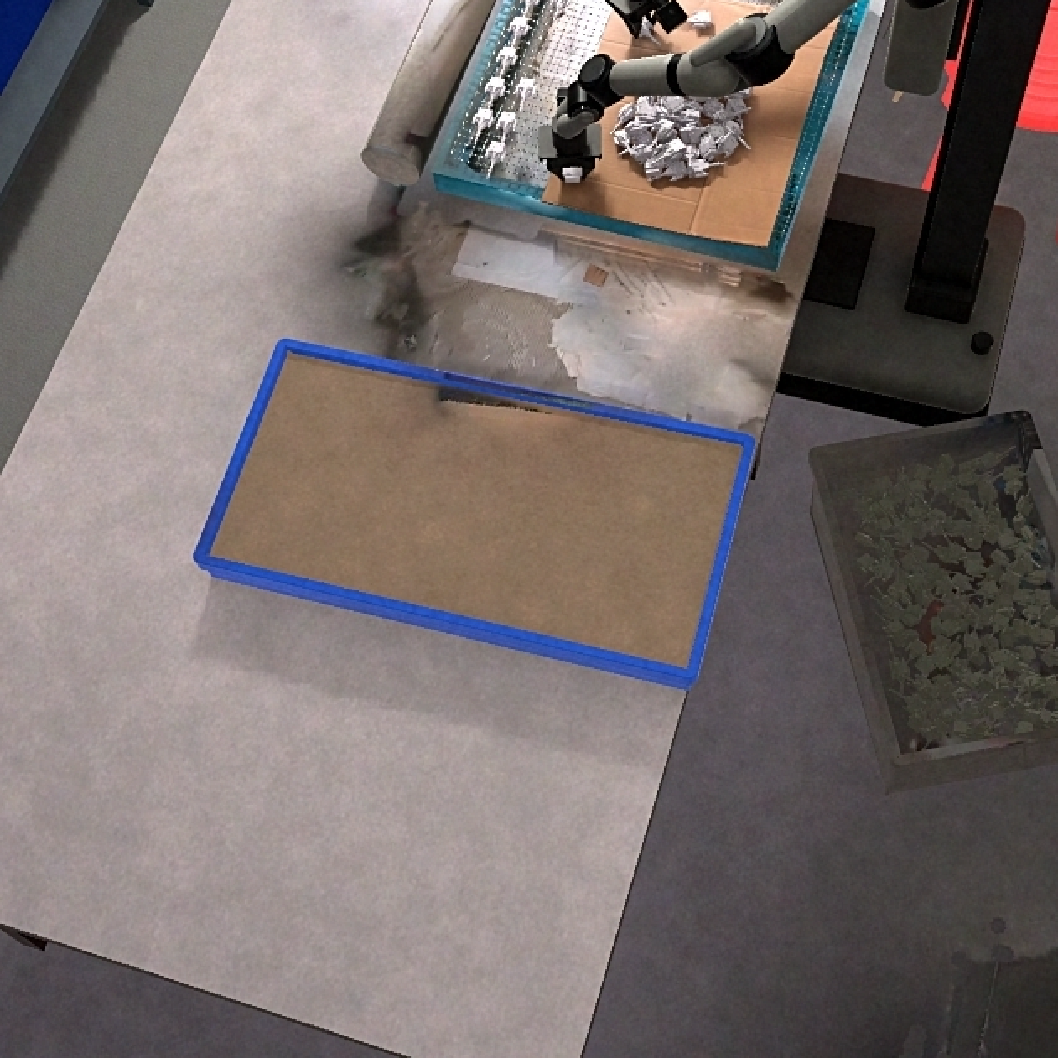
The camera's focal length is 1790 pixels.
Input: Along whichever side is longest, how long is the shallow rectangular container?
Output: Roughly 0.78m at its longest.
Input: How far does the camera sit from the shallow rectangular container?
Output: Around 2.75m.
Input: dist the shallow rectangular container at pixel <384, 488> to the big grey cylinder at pixel <458, 17>?
Output: Looks like 0.90m.
